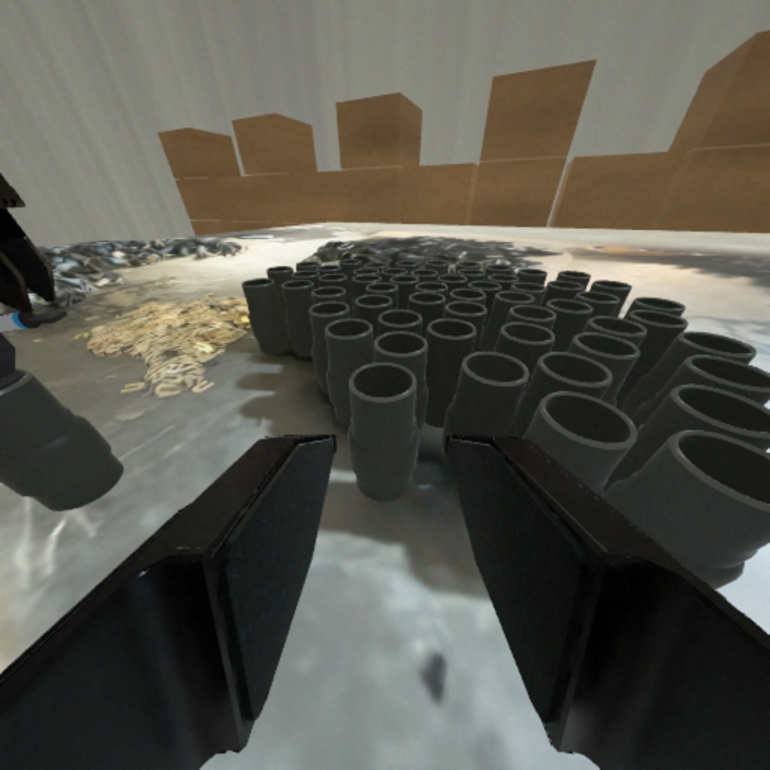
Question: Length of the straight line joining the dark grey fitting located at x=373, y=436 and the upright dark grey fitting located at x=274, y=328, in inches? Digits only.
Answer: 5.6

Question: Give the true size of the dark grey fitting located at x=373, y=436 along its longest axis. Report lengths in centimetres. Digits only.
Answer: 5.2

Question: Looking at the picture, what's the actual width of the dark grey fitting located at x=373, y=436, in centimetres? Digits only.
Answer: 2.5

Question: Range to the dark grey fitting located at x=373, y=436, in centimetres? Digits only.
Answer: 8.0

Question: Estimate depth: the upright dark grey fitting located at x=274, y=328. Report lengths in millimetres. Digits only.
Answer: 187

